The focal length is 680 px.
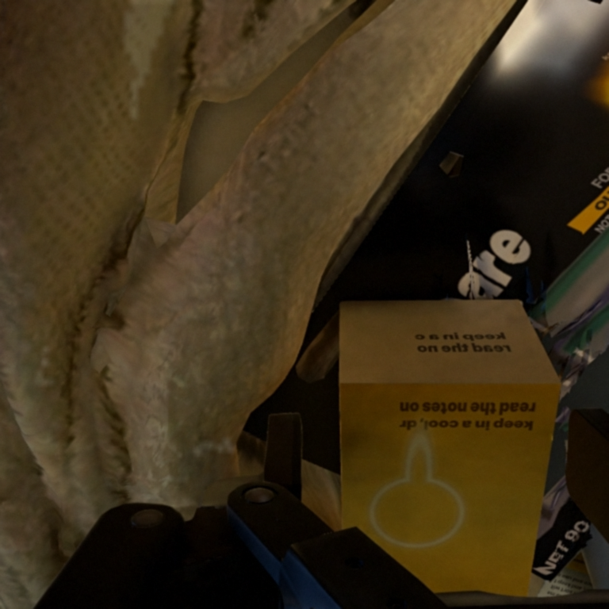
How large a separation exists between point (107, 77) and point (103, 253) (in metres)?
0.041

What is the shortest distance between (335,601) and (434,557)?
99 millimetres

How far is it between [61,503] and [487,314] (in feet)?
0.389

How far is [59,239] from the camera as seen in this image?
15.0 centimetres

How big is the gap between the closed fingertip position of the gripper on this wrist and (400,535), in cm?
2.4

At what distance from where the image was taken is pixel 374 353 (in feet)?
0.529

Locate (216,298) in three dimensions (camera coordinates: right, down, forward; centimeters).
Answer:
(-1.9, -0.1, 14.3)

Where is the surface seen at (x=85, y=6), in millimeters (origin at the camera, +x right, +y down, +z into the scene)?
(-44, -60, 138)

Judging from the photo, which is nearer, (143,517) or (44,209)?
(143,517)

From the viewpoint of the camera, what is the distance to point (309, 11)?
0.142 metres

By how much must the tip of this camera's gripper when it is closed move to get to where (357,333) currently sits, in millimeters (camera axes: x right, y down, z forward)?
(-17, -27, 1)

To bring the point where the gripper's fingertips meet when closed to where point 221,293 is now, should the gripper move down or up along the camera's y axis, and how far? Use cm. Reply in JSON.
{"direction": "up", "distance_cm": 3.6}

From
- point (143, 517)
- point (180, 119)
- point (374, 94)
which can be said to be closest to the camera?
point (143, 517)

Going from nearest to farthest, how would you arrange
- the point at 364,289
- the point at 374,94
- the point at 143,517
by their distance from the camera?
the point at 143,517 → the point at 374,94 → the point at 364,289

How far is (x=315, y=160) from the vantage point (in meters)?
0.139

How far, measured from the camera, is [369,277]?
0.599ft

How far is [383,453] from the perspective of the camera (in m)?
0.159

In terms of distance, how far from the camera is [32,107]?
0.142m

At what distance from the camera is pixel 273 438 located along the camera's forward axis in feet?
0.474

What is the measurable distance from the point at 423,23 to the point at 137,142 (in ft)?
0.216

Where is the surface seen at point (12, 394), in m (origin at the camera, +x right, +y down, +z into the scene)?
(-0.069, 0.021, 0.162)

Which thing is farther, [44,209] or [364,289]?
[364,289]

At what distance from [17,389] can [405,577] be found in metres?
0.110

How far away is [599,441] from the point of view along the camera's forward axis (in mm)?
146

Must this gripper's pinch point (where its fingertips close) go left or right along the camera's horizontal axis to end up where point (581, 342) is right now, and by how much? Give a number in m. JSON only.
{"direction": "right", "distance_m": 0.049}

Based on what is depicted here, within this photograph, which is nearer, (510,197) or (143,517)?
(143,517)

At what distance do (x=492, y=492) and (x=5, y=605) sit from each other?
0.445ft
